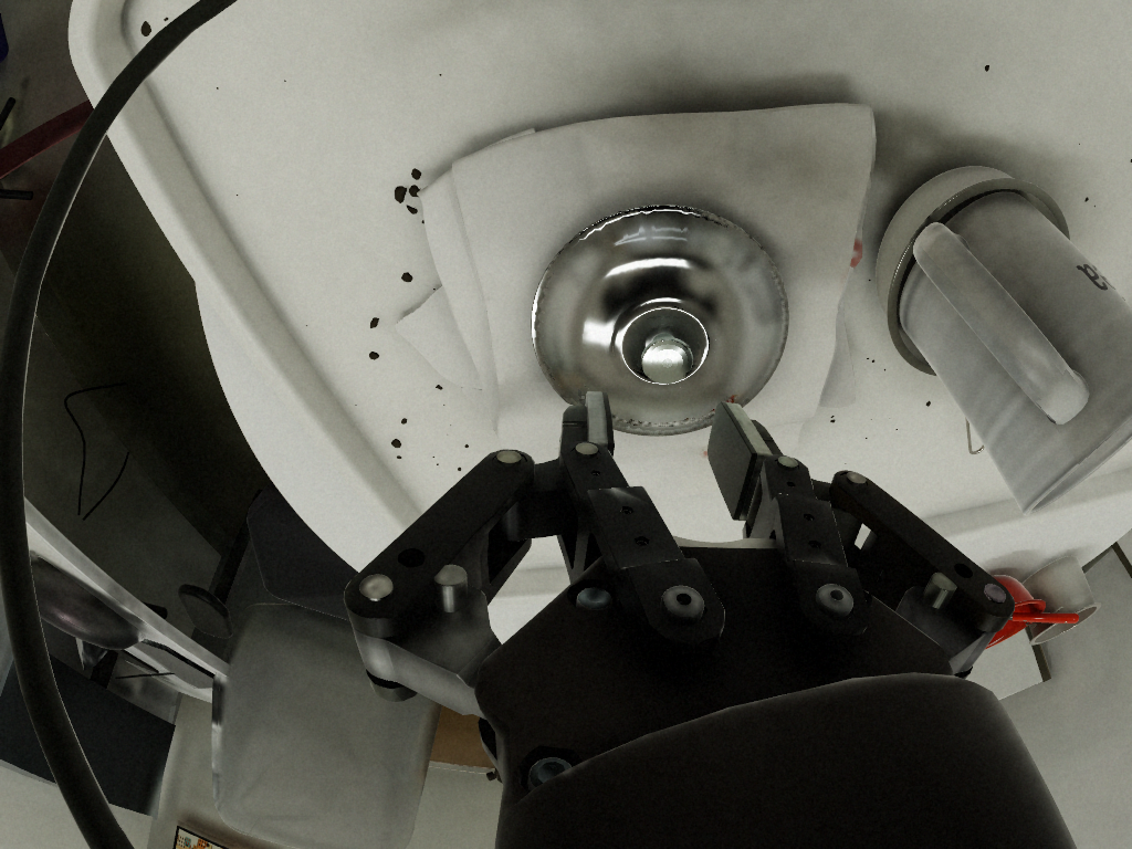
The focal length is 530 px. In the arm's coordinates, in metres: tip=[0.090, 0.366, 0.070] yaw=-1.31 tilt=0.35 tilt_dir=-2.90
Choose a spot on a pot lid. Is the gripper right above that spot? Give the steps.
Pot lid: at (616, 327)
Where the gripper would land: (653, 375)
Gap right in the picture ≈ -0.016 m
Gap up in the picture ≈ 0.018 m
Picture right, in the arm's axes = (cos(yaw), sin(yaw)) = (cos(-1.31), sin(-1.31)) = (0.258, -0.966)
Picture up, in the arm's axes = (-sin(yaw), cos(yaw)) = (0.966, 0.258)
Move = gap right × picture right + gap up × picture up = -0.016 × (0.258, -0.966) + 0.018 × (0.966, 0.258) = (0.013, 0.020) m
Goal = tip + move = (0.090, 0.366) + (0.013, 0.020) = (0.103, 0.386) m
Length of the move = √(0.013² + 0.020²) = 0.024 m
Lined up (within 0.02 m)? 0.024 ≥ 0.02, so no
